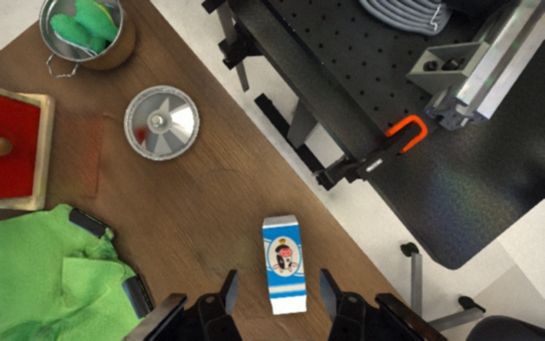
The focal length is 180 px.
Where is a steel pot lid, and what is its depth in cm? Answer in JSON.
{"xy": [162, 112], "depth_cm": 22.7}
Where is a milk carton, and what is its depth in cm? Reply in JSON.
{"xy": [278, 270], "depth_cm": 18.7}
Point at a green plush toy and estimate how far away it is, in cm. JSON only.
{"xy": [100, 20], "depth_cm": 20.8}
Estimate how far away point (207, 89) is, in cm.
23.5
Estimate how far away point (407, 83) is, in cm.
21.9
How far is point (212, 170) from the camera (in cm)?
23.1
